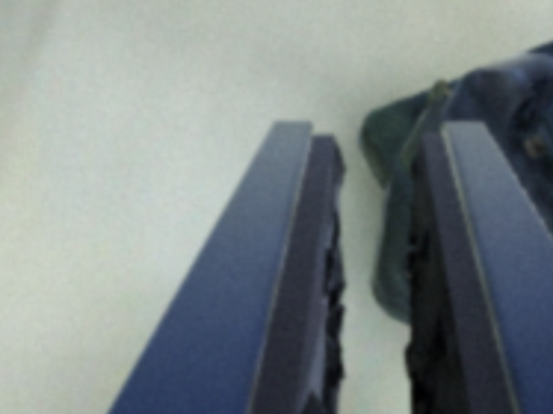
### Which has the larger distance to the camera, the spot at pixel (x=202, y=34) or the spot at pixel (x=16, y=255)?
the spot at pixel (x=202, y=34)

### What's the distance between the spot at pixel (x=187, y=140) and the spot at pixel (x=63, y=311)? No need to be exact.
roughly 3 centimeters

### What's the distance from my viewpoint to the spot at pixel (x=187, y=140)? No need to be exact.
roughly 14 centimeters

### Estimate how far from the lens the spot at pixel (x=63, y=311) is. No need to be exact.
roughly 13 centimeters

### Depth to the spot at pixel (x=25, y=181), please. No need to be exact.
roughly 14 centimeters

### I'm trying to tell which is farther from the camera, the spot at pixel (x=184, y=72) or the spot at pixel (x=7, y=344).
the spot at pixel (x=184, y=72)

